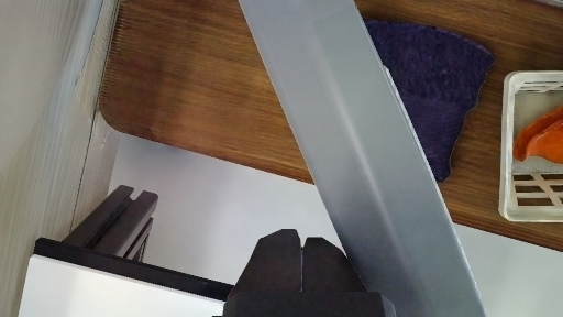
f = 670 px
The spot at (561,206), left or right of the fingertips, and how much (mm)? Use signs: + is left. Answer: -184
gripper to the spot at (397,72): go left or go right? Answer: right
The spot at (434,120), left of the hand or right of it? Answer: right
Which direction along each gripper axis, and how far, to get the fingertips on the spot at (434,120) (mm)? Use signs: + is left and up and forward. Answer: (-105, -92, 283)
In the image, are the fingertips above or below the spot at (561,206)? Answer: below
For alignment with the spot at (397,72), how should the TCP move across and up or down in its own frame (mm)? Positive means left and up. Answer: (-78, -61)
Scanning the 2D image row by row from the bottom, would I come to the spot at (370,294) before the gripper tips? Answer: yes
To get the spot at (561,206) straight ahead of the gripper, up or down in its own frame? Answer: down
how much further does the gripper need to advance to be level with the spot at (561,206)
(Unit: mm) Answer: 232
